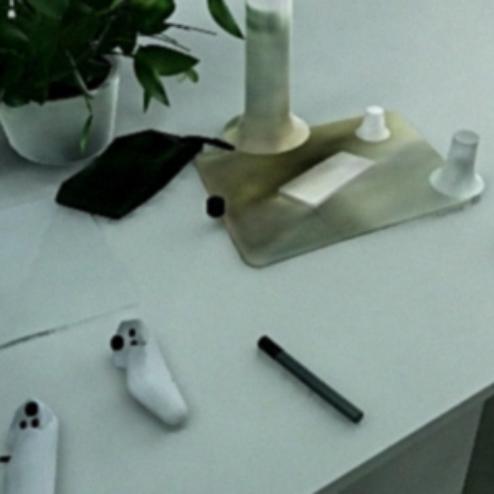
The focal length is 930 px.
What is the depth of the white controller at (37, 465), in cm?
87.1
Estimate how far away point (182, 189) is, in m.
1.288
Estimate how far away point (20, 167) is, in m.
1.307
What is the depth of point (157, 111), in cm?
144.1
